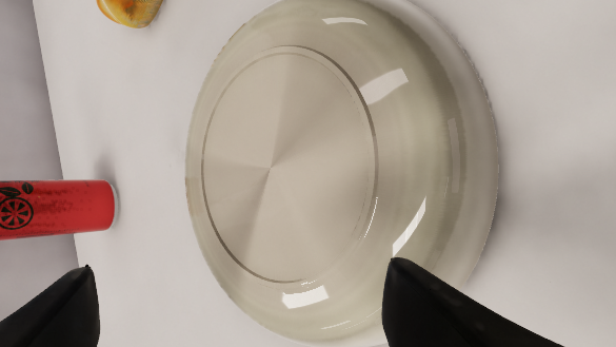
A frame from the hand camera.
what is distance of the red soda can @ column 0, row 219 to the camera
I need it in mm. 339 mm
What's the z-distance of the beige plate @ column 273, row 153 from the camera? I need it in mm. 236 mm
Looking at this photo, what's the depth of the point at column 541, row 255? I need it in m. 0.190 m
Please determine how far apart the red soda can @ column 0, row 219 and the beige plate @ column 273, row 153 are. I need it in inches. 11.1 in
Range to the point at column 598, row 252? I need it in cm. 17.9 cm
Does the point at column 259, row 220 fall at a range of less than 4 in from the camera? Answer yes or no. no
